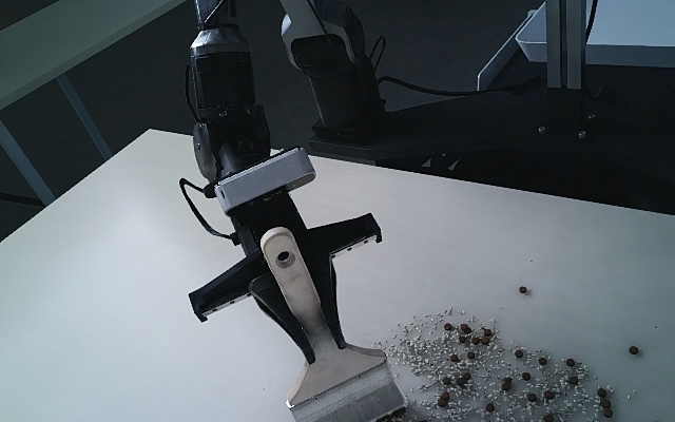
Let me know the depth of the point at (591, 281). Measure in cm. 60.5 cm
How far is the point at (647, 25) from where the picture was taken in cm? 97.1 cm
The point at (432, 401) vs the point at (637, 230): is the first one farther from the camera? No
Checking: how far is the point at (647, 25) from the point at (176, 365) in cm? 88.7 cm
Tell me how far into the scene the point at (580, 63) sits, measured from the camera. Measure in cm. 69.4 cm
What's the range from the camera to the point at (176, 365) in cm? 66.0 cm
In the actual world, the point at (637, 230) is how far from the point at (443, 238) in cm? 20.8 cm
